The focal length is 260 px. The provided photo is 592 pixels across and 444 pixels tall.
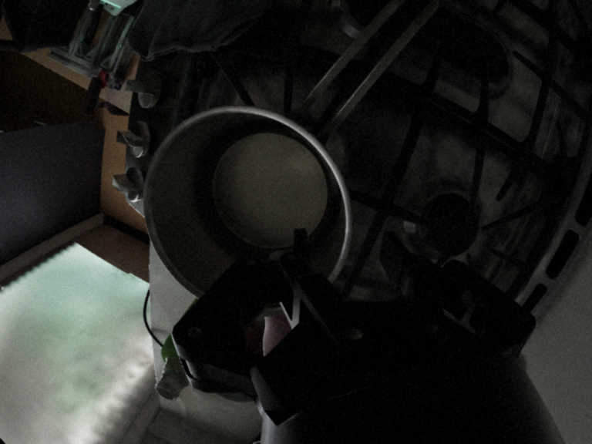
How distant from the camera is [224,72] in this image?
250mm

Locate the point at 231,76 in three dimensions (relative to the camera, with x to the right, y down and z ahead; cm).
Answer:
(-6.9, -15.7, 25.1)

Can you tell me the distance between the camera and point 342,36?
280 millimetres

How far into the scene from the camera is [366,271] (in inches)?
14.73

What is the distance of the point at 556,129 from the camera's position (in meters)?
0.24

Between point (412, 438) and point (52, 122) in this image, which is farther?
point (52, 122)

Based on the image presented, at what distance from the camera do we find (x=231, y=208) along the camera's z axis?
294 millimetres

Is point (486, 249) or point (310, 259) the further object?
point (486, 249)

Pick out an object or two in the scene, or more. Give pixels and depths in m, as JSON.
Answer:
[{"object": "range knob", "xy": [147, 98], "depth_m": 0.280}, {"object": "steel pot", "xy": [213, 165], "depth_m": 0.280}]

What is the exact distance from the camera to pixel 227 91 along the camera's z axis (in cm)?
32.5

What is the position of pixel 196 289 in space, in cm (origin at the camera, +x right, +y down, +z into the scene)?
(-9.1, 6.1, 22.4)

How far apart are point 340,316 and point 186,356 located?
0.05 m

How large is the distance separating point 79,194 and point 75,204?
0.216ft

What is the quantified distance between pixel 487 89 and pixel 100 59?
0.73 meters

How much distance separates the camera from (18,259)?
0.82 meters

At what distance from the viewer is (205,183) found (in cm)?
28.7

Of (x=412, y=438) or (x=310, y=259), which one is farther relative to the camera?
(x=310, y=259)

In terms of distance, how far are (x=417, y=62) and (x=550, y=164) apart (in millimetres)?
248
